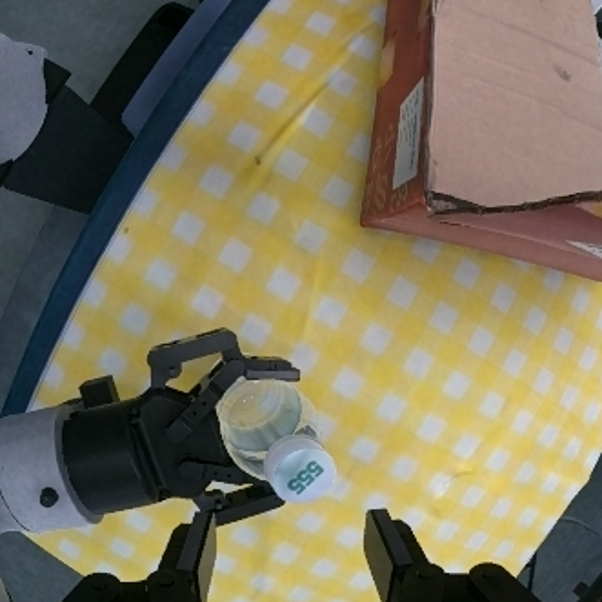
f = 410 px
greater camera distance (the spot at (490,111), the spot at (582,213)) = The spot at (490,111).
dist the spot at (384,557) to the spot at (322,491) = 3 inches.
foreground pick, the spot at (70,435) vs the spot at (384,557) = The spot at (384,557).
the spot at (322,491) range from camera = 7 inches.
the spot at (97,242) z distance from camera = 15 inches.
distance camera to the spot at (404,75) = 11 inches.
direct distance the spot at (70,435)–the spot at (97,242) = 9 inches.
